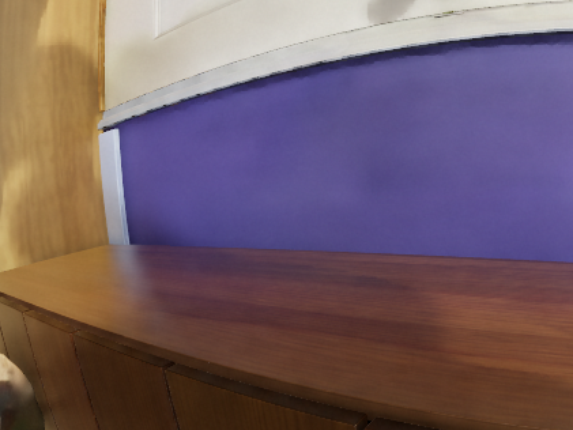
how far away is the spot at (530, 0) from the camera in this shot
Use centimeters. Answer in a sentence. Looking through the camera, the spot at (530, 0) is about 48.6 cm away.
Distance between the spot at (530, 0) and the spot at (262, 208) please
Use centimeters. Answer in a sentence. In the real scene, the spot at (530, 0) and the spot at (262, 208) are separated by 55.4 cm, point to point.
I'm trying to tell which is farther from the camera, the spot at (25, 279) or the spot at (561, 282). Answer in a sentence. As for the spot at (25, 279) and the spot at (561, 282), the farther away is the spot at (25, 279).
